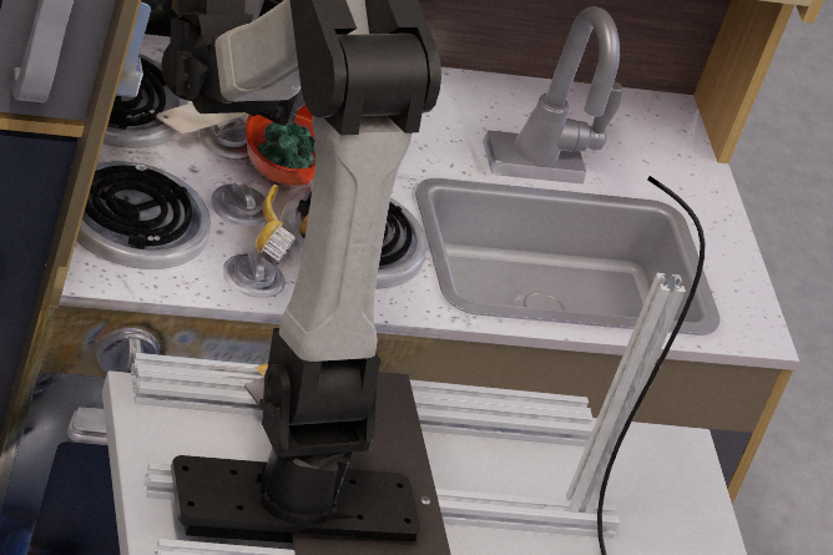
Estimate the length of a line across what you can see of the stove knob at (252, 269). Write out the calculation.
Actual span ≈ 3.8 cm
Edge pixels: (238, 258), (271, 284)
Apparent span = √((271 − 238)² + (284 − 258)²) = 42 px
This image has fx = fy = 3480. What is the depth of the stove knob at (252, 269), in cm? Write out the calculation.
Depth = focal length × actual span ÷ apparent span = 3480 × 3.8 ÷ 42 = 314.9 cm
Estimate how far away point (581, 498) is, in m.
2.875
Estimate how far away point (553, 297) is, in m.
3.245
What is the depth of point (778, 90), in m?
4.582
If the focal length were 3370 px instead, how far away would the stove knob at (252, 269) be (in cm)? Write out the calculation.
Depth = focal length × actual span ÷ apparent span = 3370 × 3.8 ÷ 42 = 304.9 cm
